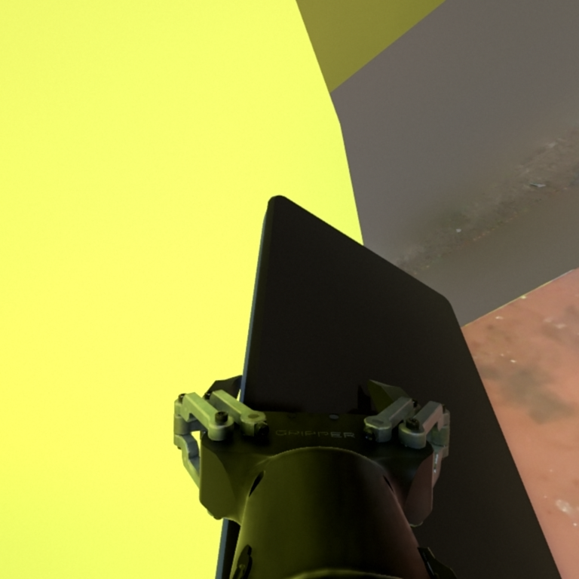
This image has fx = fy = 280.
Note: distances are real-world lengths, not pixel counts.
The Euclidean distance from the spot at pixel (418, 456) to the spot at pixel (434, 541) measures 0.166 meters.
Straight-line distance, the spot at pixel (424, 441) to the spot at pixel (235, 488): 0.073 meters.
When the spot at pixel (434, 541) and the spot at pixel (424, 441) are compared by camera distance, the farther is the spot at pixel (434, 541).
The front-to-back separation from the spot at pixel (418, 456) back to the spot at pixel (473, 359) is 0.303 meters.
